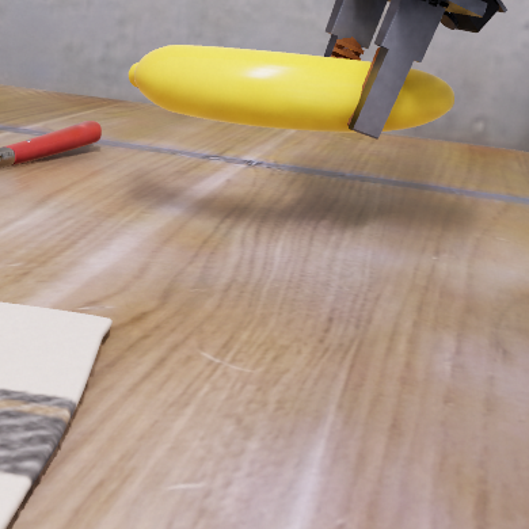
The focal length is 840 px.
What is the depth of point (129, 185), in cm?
48.5
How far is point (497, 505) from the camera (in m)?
0.20
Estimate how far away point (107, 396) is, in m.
0.23
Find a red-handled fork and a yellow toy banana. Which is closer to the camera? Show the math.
Red-handled fork: at (87, 136), depth ~ 55.8 cm
Yellow toy banana: at (286, 77), depth ~ 37.7 cm
Compare the depths: 37.7 < 55.8
Closer to the camera: yellow toy banana
